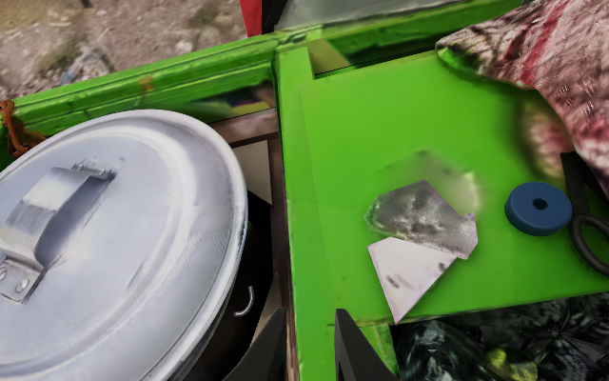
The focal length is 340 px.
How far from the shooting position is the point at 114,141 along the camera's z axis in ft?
0.906

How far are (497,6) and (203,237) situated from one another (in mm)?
350

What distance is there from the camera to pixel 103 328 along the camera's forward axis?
19.4cm

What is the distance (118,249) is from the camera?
217mm

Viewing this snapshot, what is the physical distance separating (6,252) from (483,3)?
17.60 inches

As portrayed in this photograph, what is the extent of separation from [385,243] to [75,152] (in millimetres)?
257

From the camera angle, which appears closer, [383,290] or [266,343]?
[266,343]

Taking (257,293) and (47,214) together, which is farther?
(257,293)

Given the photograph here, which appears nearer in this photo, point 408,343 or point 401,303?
point 401,303

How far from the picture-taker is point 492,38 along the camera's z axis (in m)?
0.242

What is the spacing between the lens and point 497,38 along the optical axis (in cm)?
24.0

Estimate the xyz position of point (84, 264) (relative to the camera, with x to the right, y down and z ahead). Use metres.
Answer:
(-0.141, 0.047, 0.216)

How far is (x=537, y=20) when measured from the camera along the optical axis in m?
0.232

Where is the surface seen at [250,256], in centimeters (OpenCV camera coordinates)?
(-4.8, 5.9, 30.2)

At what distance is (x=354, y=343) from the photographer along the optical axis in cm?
8.1

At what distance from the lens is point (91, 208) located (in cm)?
24.0

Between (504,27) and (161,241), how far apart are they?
0.288m
